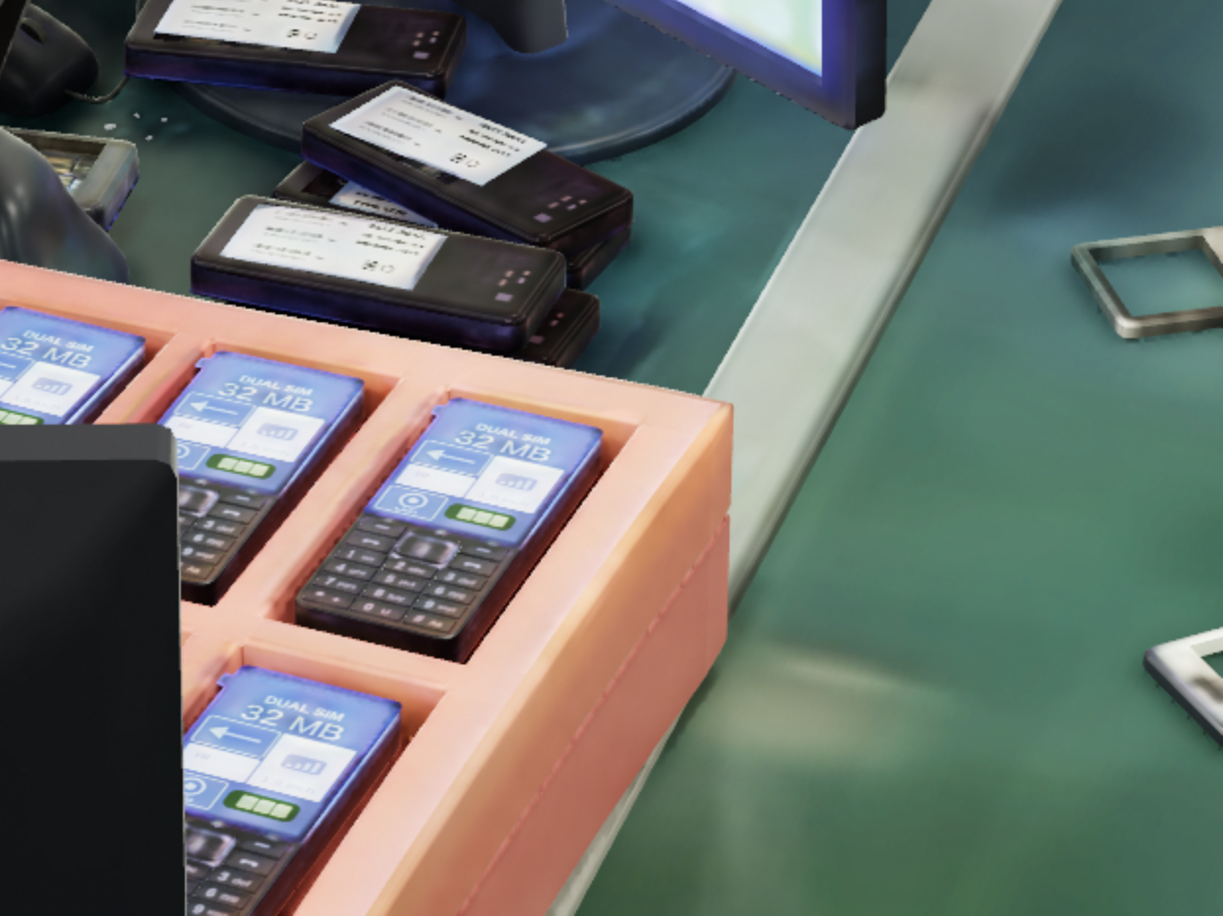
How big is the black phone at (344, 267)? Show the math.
Actual size ≈ 11.4 cm
Edge pixels: (202, 241), (552, 305)
Apparent size = √((552 − 202)² + (305 − 241)²) = 356 px
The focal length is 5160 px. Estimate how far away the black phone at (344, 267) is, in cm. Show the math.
Distance from the camera = focal length × actual size / apparent size = 5160 × 11.4 / 356 = 165.2 cm
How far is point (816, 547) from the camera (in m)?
1.539
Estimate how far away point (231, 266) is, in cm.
162.2
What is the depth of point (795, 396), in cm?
160.4
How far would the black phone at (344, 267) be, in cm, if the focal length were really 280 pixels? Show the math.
Distance from the camera = focal length × actual size / apparent size = 280 × 11.4 / 356 = 9.0 cm
